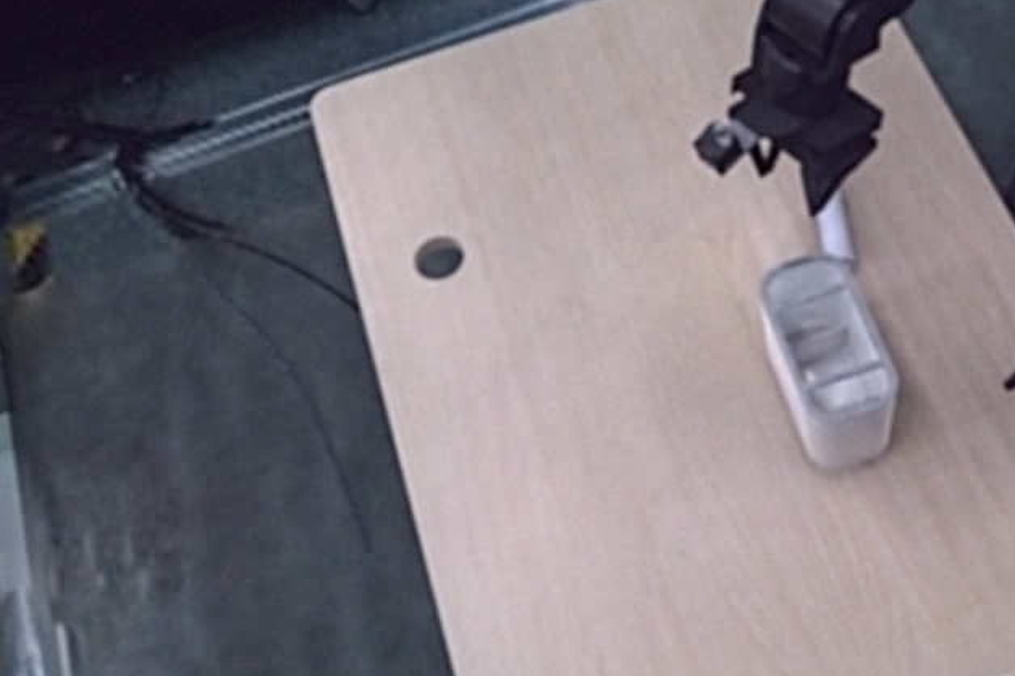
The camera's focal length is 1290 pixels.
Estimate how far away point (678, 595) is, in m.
1.064
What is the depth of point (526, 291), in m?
1.215
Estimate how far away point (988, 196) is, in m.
1.222
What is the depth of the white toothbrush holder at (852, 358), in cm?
108.5
